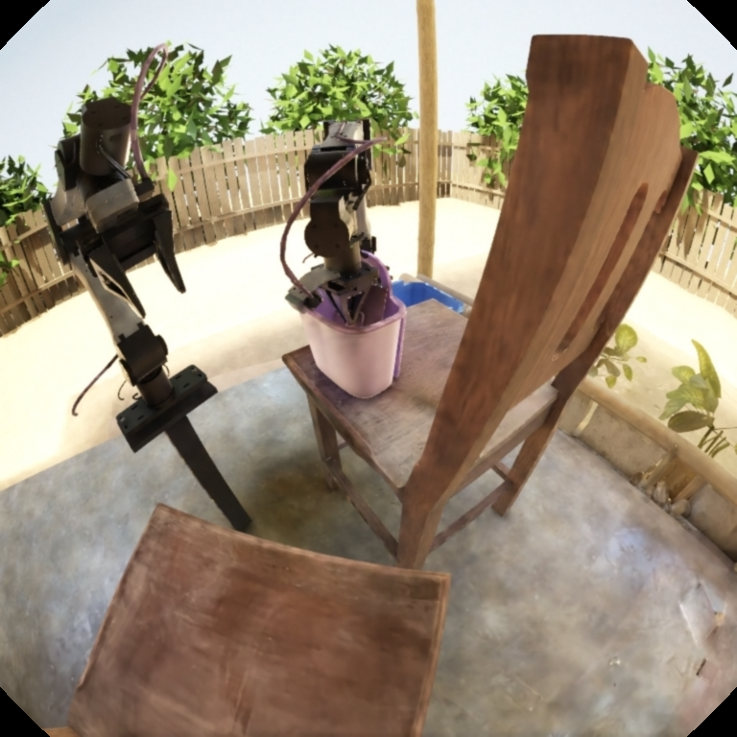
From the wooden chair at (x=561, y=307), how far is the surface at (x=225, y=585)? roughly 17.8 inches
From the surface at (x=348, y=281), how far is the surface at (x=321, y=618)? roughly 17.2 inches
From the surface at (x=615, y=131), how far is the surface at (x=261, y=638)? roughly 20.1 inches
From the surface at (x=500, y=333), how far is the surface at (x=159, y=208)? roughly 13.0 inches
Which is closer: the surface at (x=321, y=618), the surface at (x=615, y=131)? the surface at (x=615, y=131)
